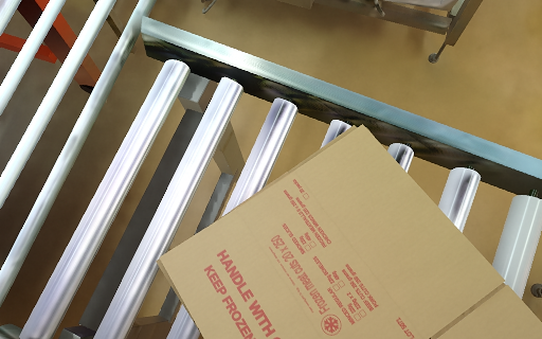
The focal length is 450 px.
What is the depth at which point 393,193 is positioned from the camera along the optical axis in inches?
24.94

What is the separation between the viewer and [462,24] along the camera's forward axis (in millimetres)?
1352

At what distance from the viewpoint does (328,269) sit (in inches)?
23.68

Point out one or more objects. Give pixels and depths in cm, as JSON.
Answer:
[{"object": "silver roller conveyor", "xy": [175, 46], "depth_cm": 73.9}, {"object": "orange box machine", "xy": [71, 59], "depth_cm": 74.3}]

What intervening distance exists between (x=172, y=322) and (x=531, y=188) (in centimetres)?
92.8

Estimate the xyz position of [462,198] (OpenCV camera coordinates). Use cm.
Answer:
(28.8, 4.4, 67.5)

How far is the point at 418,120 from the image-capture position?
68.8 cm

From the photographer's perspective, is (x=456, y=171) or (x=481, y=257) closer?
(x=481, y=257)

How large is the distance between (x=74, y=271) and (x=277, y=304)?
0.315 metres

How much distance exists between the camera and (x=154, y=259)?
0.671m

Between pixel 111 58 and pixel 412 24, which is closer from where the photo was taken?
pixel 111 58

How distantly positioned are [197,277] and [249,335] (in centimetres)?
10.6

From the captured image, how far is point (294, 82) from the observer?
71.1 centimetres

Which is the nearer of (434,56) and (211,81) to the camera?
(211,81)

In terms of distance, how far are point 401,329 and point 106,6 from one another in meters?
0.694

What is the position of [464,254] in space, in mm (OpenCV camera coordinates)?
(254, 112, 587)

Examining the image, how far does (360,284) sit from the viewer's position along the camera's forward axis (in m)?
0.589

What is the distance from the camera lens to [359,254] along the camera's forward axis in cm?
60.5
